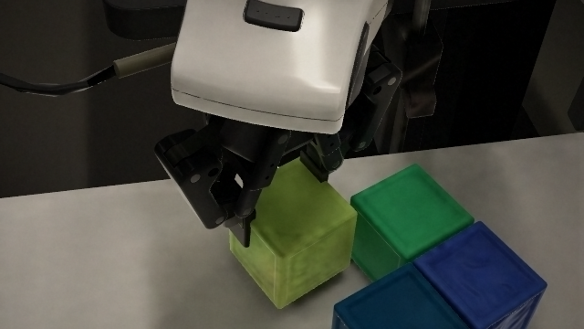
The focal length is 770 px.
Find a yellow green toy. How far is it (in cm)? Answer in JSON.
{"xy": [304, 251], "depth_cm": 43.4}
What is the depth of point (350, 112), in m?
0.458
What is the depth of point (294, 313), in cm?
47.5
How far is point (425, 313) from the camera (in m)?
0.418
